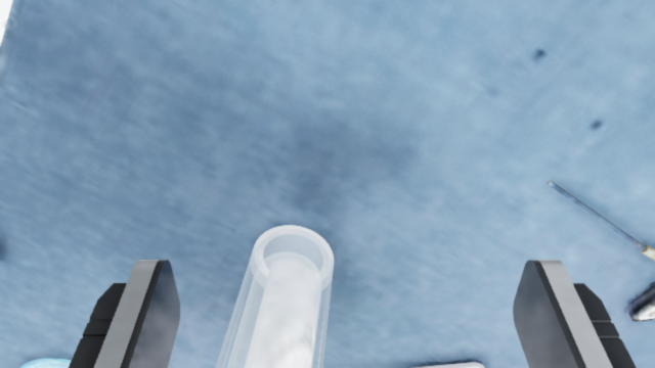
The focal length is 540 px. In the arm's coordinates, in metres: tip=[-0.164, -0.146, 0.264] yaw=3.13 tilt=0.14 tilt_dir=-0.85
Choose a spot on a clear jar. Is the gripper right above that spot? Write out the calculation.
Clear jar: at (281, 309)
Spot straight below the gripper: (370, 33)
Error right in the picture ≈ -0.044 m
Error up in the picture ≈ -0.142 m
Picture right, in the arm's axes = (cos(yaw), sin(yaw)) = (cos(3.13), sin(3.13)) = (-1.000, 0.012)
Picture up, in the arm's axes = (-sin(yaw), cos(yaw)) = (-0.012, -1.000)
Move = error right × picture right + error up × picture up = -0.044 × (-1.000, 0.012) + (-0.142) × (-0.012, -1.000) = (0.046, 0.141) m
Target = tip + move = (-0.164, -0.146) + (0.046, 0.141) = (-0.118, -0.005) m
Distance to move = √(0.046² + 0.141²) = 0.148 m
Lined up (within 0.02 m)? 0.148 ≥ 0.02, so no
